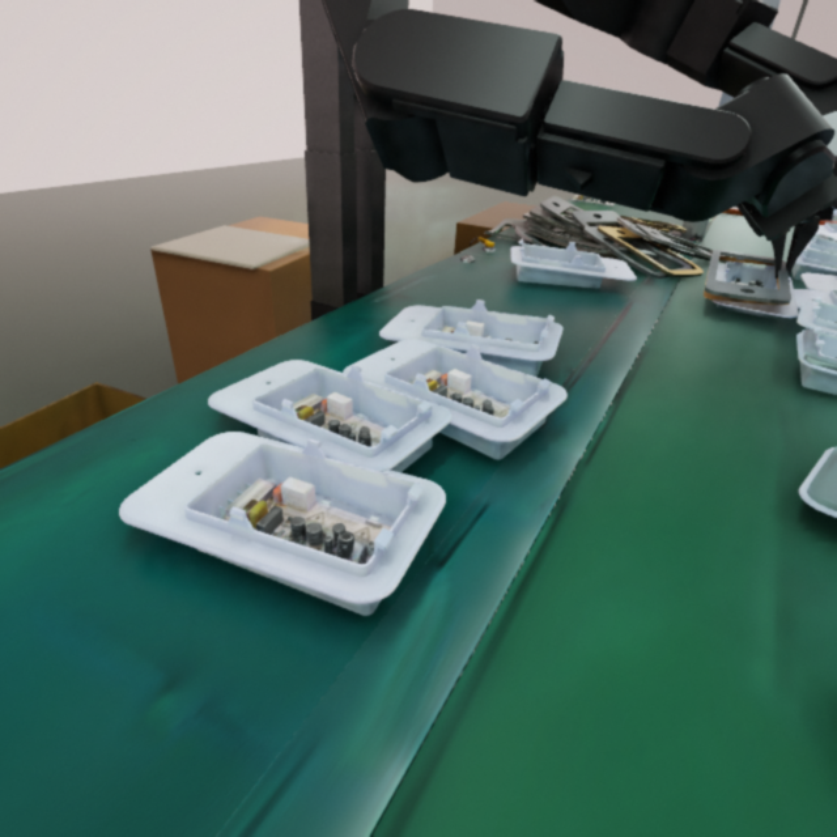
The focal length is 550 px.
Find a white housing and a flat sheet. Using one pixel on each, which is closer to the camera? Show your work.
White housing: at (529, 268), depth ~ 78.3 cm
Flat sheet: at (239, 251), depth ~ 159.4 cm
Comparison: 78.3 < 159.4
Answer: white housing
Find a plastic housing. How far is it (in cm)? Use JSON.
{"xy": [513, 411], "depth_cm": 40.3}
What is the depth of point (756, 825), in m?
0.220
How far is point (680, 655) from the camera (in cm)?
28.5
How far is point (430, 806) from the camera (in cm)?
22.0
